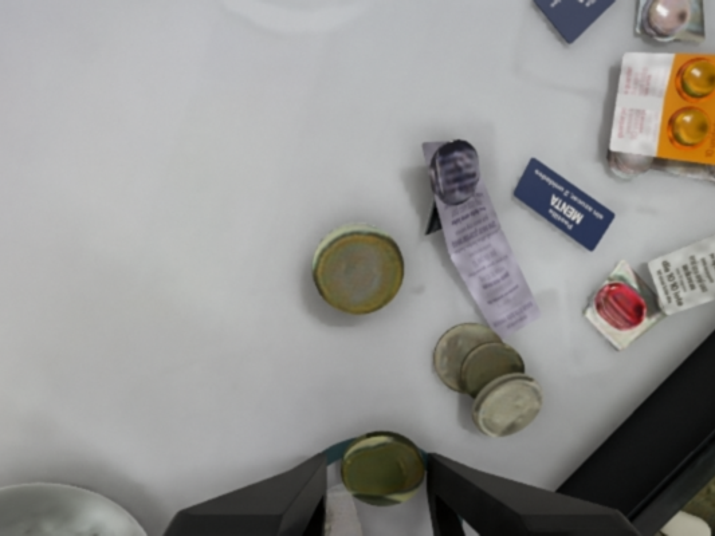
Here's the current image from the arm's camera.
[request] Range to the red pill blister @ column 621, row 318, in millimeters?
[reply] 137 mm
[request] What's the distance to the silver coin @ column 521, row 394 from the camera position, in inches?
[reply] 5.4 in
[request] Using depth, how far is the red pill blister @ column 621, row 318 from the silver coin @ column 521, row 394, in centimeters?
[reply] 3.9 cm
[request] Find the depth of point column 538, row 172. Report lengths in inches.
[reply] 5.3 in
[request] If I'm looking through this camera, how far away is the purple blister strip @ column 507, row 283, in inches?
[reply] 5.5 in
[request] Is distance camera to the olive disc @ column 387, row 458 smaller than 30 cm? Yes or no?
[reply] Yes
